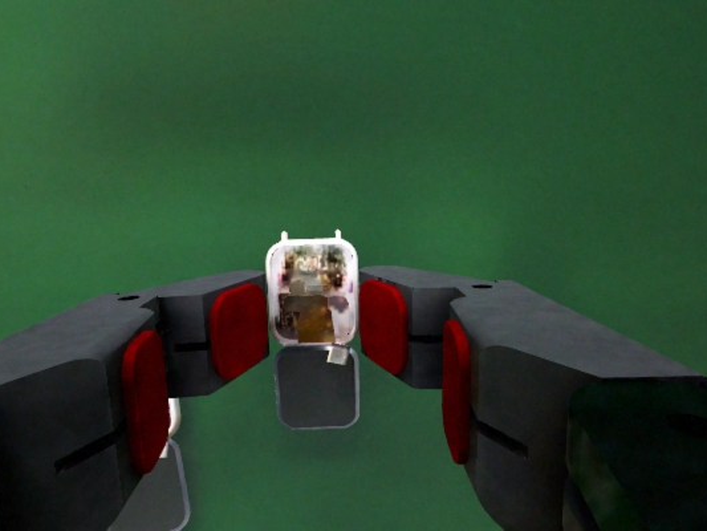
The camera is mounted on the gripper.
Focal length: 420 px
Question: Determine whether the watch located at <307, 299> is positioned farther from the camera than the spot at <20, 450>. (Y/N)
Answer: Y

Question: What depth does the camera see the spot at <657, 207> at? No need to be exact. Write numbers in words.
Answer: twenty-six centimetres

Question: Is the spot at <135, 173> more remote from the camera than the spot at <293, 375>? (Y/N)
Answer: Y

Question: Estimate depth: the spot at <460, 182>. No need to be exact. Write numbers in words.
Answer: twenty-six centimetres

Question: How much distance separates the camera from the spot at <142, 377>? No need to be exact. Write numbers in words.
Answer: nine centimetres

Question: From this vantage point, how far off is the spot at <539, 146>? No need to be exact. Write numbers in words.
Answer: twenty-eight centimetres

